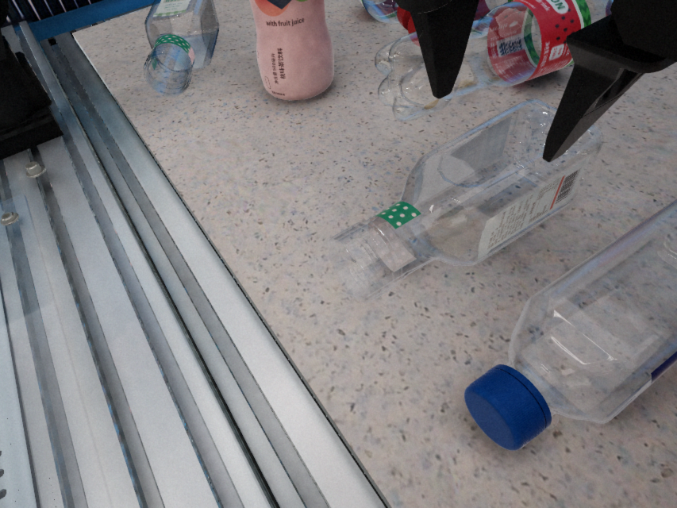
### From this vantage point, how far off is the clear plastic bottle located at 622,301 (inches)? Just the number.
7.3

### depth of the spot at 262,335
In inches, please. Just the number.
10.2

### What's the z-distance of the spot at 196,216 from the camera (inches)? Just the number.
12.3

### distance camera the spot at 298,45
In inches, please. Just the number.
14.2

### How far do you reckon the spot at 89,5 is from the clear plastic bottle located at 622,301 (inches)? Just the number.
29.9

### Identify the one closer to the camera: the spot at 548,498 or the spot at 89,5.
spot at 548,498

